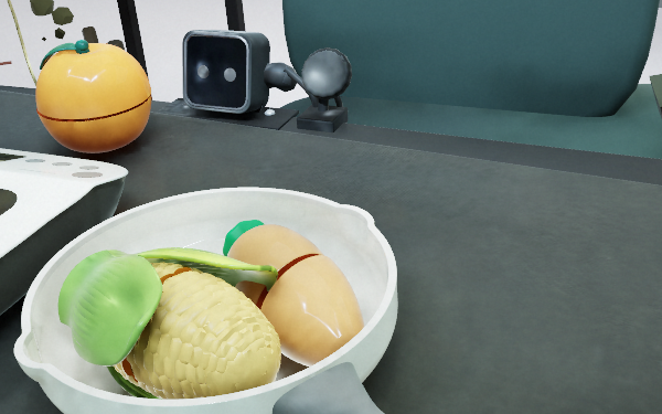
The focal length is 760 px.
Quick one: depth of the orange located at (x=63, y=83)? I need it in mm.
Approximately 378 millimetres.
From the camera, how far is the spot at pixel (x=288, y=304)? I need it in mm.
232 millimetres, roughly.
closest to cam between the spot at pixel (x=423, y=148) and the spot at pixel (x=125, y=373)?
The spot at pixel (x=125, y=373).
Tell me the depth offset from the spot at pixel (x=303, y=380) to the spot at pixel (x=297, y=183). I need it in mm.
Approximately 166 millimetres.
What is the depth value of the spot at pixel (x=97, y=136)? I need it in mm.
The spot at pixel (x=97, y=136) sits about 389 millimetres away.
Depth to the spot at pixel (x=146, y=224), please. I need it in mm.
Depth: 291 millimetres.
